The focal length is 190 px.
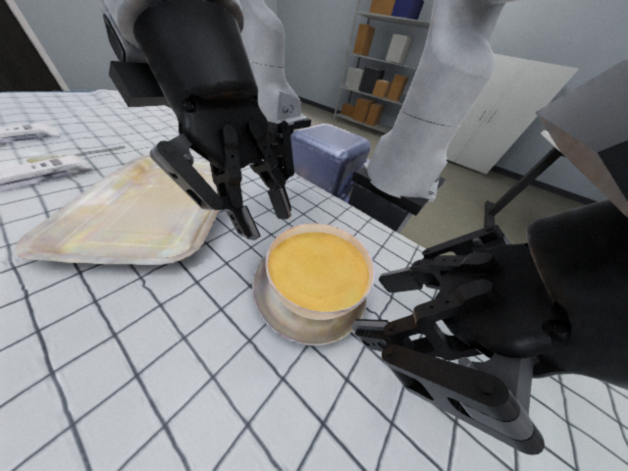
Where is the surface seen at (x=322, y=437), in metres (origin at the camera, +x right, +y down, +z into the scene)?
(0.007, 0.162, 0.149)

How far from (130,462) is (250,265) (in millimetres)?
172

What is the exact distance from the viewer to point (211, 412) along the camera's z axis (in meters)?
0.15

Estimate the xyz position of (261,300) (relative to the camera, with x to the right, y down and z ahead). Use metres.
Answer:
(-0.059, 0.074, 0.210)

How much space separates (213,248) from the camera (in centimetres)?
25.6

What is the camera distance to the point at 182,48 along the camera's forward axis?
0.12 meters

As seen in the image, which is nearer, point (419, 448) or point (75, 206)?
point (419, 448)

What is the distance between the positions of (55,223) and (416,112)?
0.54 meters

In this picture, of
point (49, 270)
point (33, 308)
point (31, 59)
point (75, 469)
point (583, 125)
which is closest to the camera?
point (583, 125)

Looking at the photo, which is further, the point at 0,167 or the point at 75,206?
the point at 0,167

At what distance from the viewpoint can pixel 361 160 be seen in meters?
0.61

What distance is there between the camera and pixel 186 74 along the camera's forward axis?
0.13 m

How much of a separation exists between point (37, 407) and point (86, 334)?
50mm

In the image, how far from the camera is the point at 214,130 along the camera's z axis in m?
0.15

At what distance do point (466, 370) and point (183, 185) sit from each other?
21.3 cm

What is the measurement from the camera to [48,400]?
0.457 feet

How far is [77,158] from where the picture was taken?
316 mm
